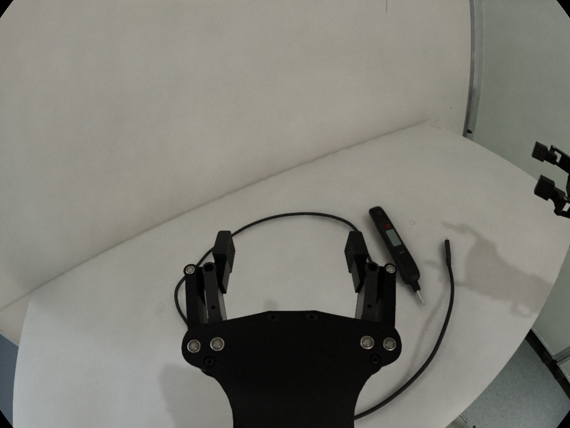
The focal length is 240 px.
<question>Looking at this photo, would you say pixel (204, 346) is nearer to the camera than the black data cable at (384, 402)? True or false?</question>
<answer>True</answer>
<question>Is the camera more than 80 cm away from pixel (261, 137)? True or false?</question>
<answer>False</answer>
